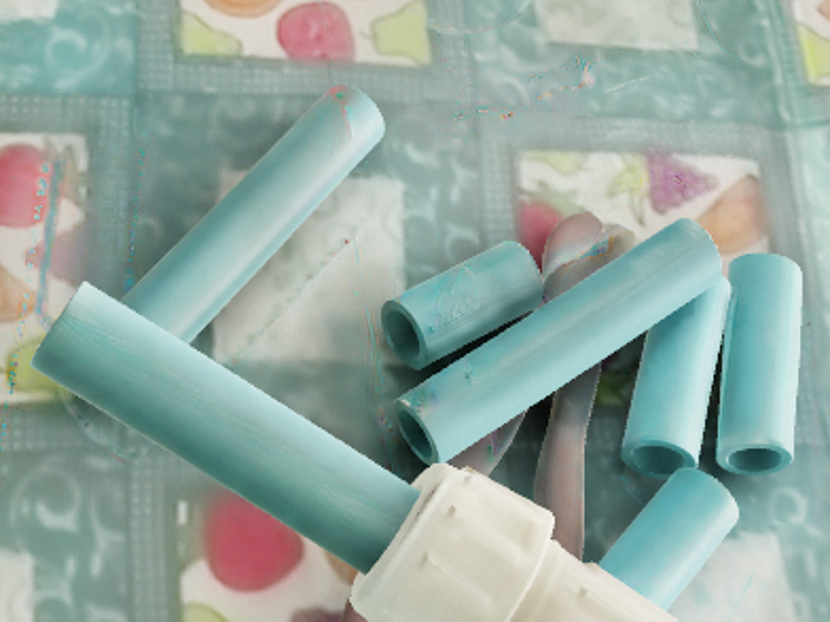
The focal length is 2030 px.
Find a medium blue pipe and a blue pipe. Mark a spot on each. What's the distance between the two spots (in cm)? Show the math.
Medium blue pipe: pixel (274, 185), depth ≈ 56.3 cm
Blue pipe: pixel (629, 303), depth ≈ 55.5 cm
Difference across the image ≈ 10.2 cm
Depth difference = 56.3 - 55.5 = 0.8 cm
Straight-line distance = √(difference across the image² + depth difference²) = √(10.2² + 0.8²) = 10.2 cm
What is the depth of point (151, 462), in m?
0.538
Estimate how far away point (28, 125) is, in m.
0.579
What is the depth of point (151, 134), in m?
0.588
